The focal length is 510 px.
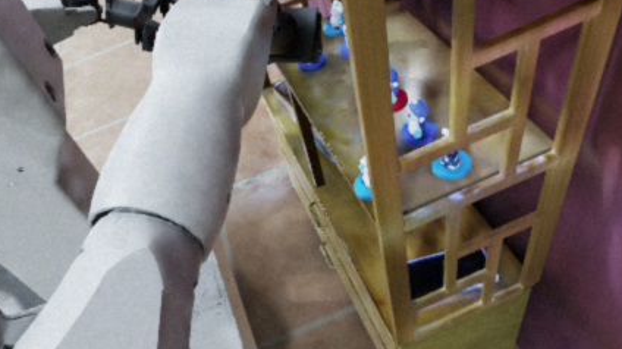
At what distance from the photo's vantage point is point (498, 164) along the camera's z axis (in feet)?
1.968

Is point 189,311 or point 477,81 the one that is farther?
point 477,81

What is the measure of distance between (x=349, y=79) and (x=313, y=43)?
0.346ft

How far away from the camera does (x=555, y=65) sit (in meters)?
0.639

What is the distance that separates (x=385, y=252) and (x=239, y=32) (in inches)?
11.63

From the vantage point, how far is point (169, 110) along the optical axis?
412 mm

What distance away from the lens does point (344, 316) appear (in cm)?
123.6

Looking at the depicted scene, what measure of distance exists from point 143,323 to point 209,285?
0.815 meters

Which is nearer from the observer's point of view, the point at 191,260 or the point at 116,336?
the point at 116,336

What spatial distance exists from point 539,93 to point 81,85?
2067 millimetres

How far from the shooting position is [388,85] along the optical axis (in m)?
0.438

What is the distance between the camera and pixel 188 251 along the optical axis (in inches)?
14.33

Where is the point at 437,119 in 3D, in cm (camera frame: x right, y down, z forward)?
(16.3, -6.9, 67.3)

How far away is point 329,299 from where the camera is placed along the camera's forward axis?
1275 mm

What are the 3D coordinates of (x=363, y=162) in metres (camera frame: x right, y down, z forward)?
(0.060, -0.013, 0.602)

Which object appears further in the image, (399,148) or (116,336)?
(399,148)

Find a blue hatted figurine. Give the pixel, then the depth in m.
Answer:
[418,112], 0.623 m

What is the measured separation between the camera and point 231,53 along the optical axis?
18.39 inches
